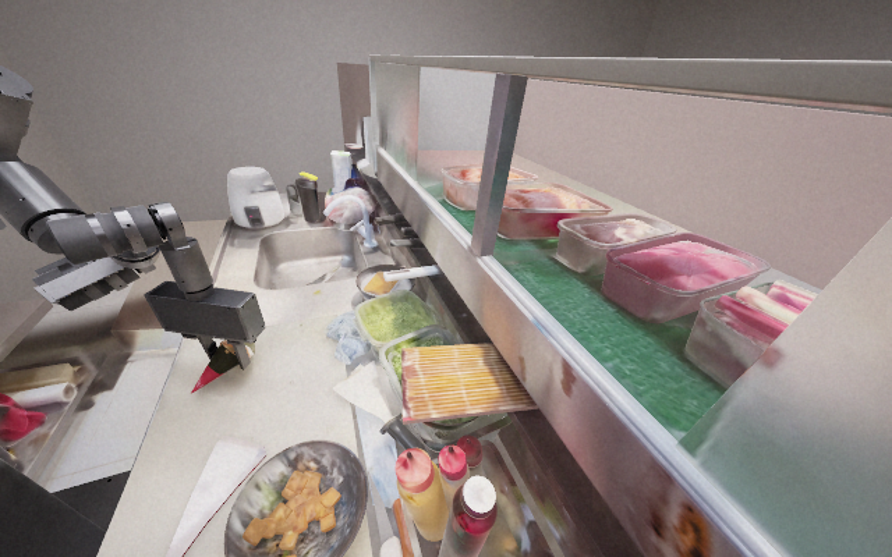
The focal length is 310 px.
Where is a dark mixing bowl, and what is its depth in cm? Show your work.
Pixel: (258, 493)
Endpoints: (235, 498), (367, 498)
Size in pixels = 367 - 235 = 132 px
Physical size ≈ 17.3 cm
Distance from the camera = focal length × physical size / size in pixels = 310 × 17.3 / 132 = 40.6 cm
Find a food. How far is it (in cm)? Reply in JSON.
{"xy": [520, 202], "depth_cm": 52.9}
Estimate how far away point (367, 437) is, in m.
0.581
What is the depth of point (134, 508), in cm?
44.2
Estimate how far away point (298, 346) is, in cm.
72.0
